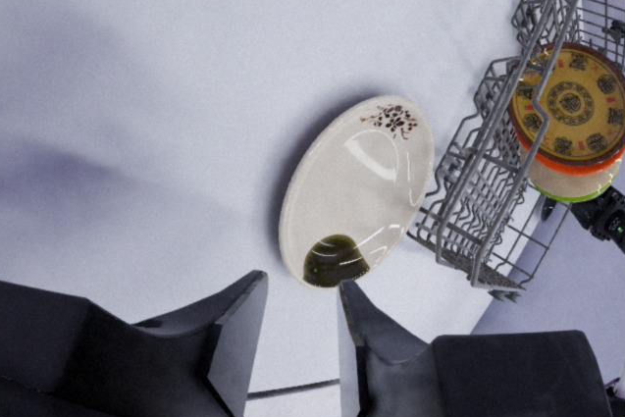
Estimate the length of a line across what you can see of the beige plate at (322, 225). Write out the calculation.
Actual span: about 14.7 cm
Edges: (308, 288), (403, 97)
Span in pixels = sqrt((403 - 308)^2 + (288 - 97)^2) = 213 px
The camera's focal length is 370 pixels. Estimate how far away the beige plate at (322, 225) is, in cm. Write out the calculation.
Depth = focal length * actual span / span in pixels = 370 * 14.7 / 213 = 25.5 cm
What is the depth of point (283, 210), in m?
0.209
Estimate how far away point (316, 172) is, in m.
0.231
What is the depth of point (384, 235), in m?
0.317
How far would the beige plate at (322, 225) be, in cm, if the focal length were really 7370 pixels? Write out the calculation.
Depth = focal length * actual span / span in pixels = 7370 * 14.7 / 213 = 508.6 cm
